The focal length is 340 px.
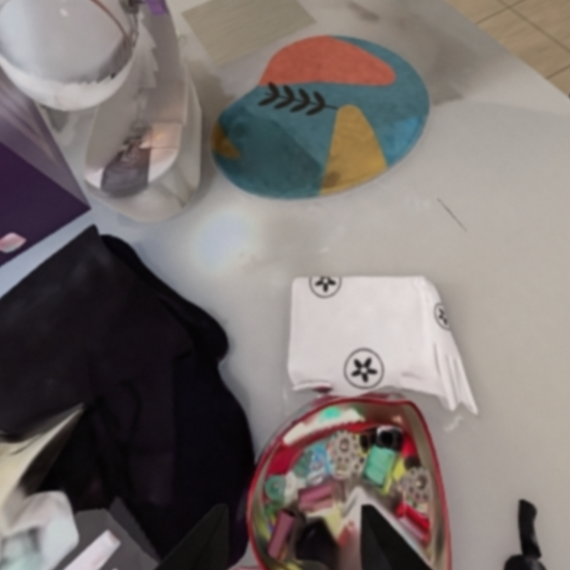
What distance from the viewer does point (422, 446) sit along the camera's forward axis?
23.2 cm

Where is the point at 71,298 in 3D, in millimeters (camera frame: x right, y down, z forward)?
(-150, 6, 249)

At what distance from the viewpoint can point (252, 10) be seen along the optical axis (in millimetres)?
402

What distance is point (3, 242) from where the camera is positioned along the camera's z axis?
0.316m

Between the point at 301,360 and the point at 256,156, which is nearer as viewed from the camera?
the point at 301,360

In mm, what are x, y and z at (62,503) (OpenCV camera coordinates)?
(-125, 121, 215)

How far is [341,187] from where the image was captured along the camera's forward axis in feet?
1.033

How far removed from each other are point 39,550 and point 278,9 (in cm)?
55.4

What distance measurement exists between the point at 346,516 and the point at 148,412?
0.142 metres

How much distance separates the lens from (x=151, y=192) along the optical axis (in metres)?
0.284

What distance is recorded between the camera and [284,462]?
25.7cm

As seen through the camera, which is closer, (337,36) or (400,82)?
(400,82)

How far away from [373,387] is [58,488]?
204 mm

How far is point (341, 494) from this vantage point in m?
0.234

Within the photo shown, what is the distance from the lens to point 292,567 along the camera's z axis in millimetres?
224

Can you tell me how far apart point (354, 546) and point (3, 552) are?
0.198 m
